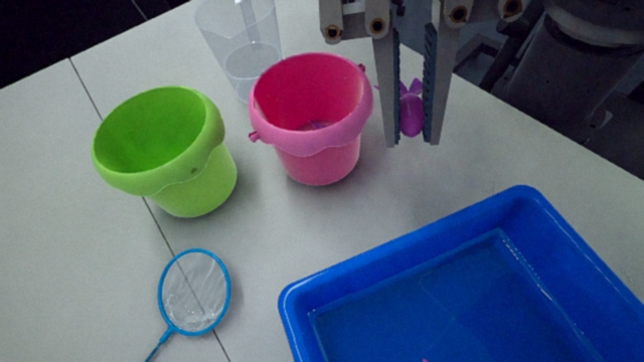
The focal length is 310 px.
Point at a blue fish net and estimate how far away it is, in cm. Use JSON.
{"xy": [200, 294], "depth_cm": 28.2}
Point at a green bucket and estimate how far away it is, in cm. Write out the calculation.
Location: (132, 142)
Opposite edges: (147, 198), (196, 89)
Size in pixels = sqrt((196 - 147)^2 + (198 - 89)^2) = 120 px
Actual size ≈ 11.0 cm
Depth = focal length * actual size / size in pixels = 310 * 11.0 / 120 = 28.4 cm
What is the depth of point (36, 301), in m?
0.300
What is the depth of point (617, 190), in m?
0.298
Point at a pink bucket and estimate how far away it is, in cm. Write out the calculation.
Location: (335, 80)
Opposite edges: (288, 174), (327, 52)
Size in pixels = sqrt((327 - 288)^2 + (174 - 52)^2) = 128 px
Actual size ≈ 13.0 cm
Depth = focal length * actual size / size in pixels = 310 * 13.0 / 128 = 31.5 cm
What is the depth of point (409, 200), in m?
0.315
